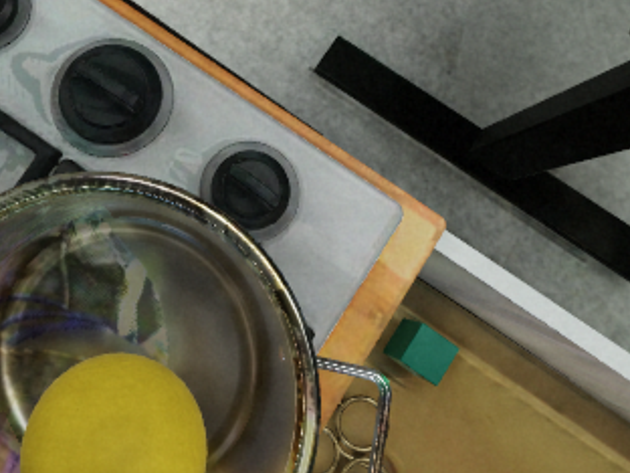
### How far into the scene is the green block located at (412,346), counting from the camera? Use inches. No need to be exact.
Around 13 inches.

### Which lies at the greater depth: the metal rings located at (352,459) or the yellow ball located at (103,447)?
The metal rings.

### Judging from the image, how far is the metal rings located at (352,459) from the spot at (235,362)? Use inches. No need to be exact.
Around 7 inches.

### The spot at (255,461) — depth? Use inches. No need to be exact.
Around 7 inches.

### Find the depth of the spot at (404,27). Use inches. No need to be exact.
Around 36 inches.

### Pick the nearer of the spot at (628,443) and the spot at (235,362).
The spot at (235,362).

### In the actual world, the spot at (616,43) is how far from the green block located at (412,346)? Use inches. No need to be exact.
Around 35 inches.

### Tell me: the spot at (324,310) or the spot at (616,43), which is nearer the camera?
The spot at (324,310).

